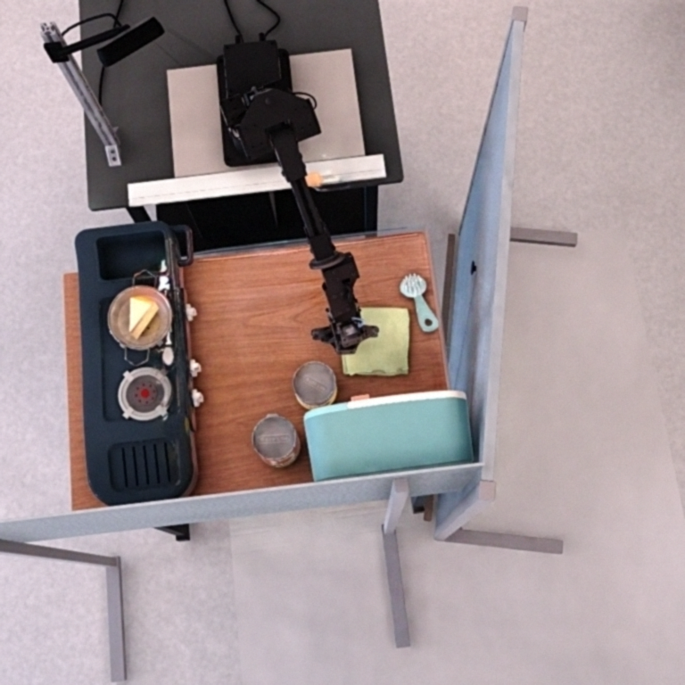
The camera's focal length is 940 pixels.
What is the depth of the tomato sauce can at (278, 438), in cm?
137.9
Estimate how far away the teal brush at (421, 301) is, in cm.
154.0
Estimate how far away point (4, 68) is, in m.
2.40
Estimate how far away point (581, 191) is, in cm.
227.2
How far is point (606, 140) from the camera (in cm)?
230.6
